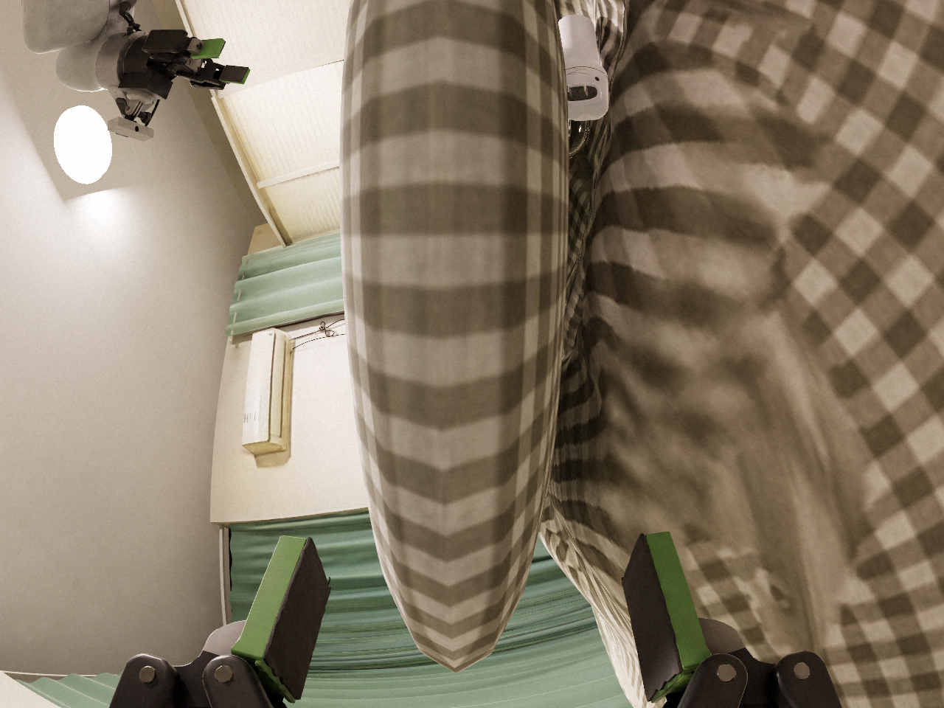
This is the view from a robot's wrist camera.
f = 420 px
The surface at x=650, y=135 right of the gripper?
yes
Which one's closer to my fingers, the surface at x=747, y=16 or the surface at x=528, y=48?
the surface at x=528, y=48
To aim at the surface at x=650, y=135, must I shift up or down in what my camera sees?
up
